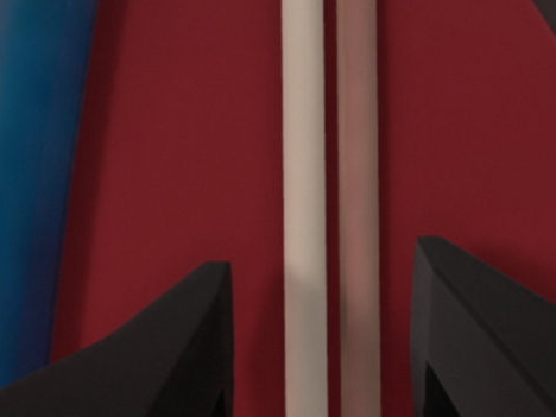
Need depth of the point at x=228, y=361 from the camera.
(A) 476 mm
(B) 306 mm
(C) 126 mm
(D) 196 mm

(C)

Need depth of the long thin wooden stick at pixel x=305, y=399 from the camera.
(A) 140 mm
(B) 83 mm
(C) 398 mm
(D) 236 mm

(A)

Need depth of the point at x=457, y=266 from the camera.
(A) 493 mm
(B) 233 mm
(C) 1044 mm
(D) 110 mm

(D)

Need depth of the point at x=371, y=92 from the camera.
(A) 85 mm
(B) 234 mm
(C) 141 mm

(C)

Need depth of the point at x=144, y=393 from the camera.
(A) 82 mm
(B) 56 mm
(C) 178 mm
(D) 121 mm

(A)

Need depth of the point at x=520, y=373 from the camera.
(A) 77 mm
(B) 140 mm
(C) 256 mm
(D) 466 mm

(A)

